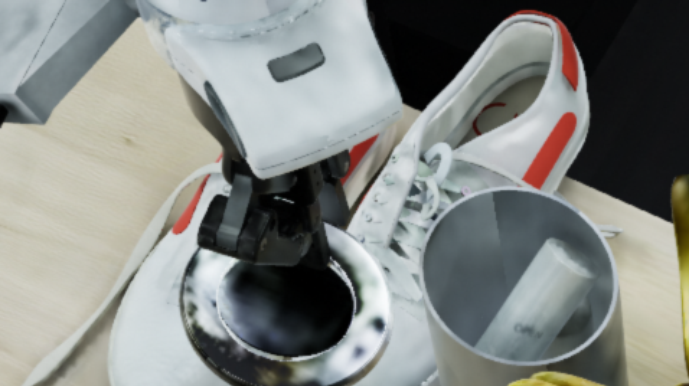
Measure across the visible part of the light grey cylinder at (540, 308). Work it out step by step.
True span ~ 3.0 cm
Endpoints: (513, 289), (564, 325)
Span in pixels = sqrt((564 - 513)**2 + (325 - 289)**2) = 62 px
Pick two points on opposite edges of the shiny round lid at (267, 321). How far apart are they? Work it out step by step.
True span ~ 9.2 cm
Endpoints: (187, 339), (392, 294)
Span in pixels = sqrt((392 - 187)**2 + (339 - 294)**2) = 210 px
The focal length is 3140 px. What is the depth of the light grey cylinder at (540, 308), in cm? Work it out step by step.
Depth = focal length * true span / span in pixels = 3140 * 3.0 / 62 = 151.9 cm
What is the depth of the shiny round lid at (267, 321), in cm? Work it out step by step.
Depth = focal length * true span / span in pixels = 3140 * 9.2 / 210 = 137.6 cm
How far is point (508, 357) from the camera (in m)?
1.495
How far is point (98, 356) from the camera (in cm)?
162.6
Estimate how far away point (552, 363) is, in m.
1.452
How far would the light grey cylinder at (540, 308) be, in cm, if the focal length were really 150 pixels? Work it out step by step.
Depth = focal length * true span / span in pixels = 150 * 3.0 / 62 = 7.3 cm
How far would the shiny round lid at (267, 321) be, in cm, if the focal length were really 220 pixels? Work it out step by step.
Depth = focal length * true span / span in pixels = 220 * 9.2 / 210 = 9.6 cm
